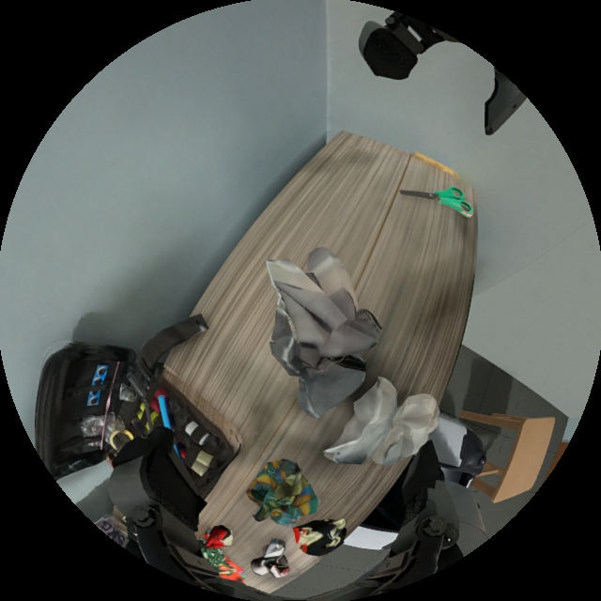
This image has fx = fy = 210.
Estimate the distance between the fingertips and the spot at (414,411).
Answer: 10.5cm
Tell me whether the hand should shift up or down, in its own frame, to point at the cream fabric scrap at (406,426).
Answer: Down
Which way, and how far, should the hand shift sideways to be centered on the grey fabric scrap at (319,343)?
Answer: Right 1.4cm
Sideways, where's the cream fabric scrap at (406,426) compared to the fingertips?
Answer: Right 8.4cm
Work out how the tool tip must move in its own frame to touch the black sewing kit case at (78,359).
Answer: Left 17.8cm; up 2.8cm; forward 1.1cm
